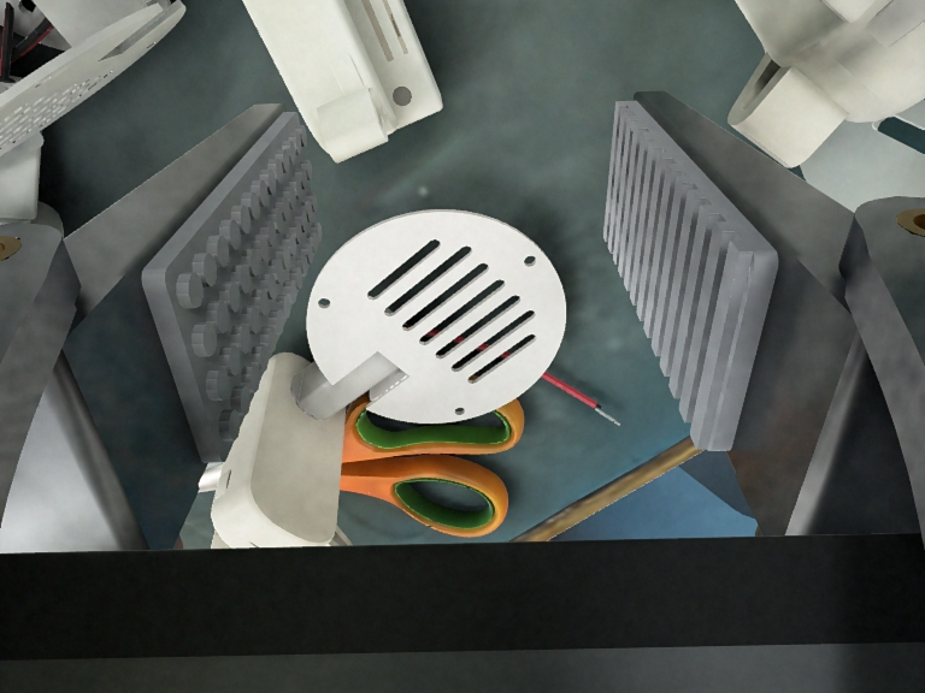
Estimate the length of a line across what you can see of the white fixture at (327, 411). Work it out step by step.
Physical span ≈ 13.0 cm
Opposite edges: (210, 514), (526, 237)
Apparent span = √((526 - 210)² + (514 - 237)²) = 420 px
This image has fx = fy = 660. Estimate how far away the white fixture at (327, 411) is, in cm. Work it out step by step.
Depth = focal length × physical span / apparent span = 660 × 13.0 / 420 = 20.4 cm
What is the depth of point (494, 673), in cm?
2.4
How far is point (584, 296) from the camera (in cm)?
22.0
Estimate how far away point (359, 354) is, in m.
0.217
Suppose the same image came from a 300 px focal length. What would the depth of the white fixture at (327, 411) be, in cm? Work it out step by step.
Depth = focal length × physical span / apparent span = 300 × 13.0 / 420 = 9.3 cm
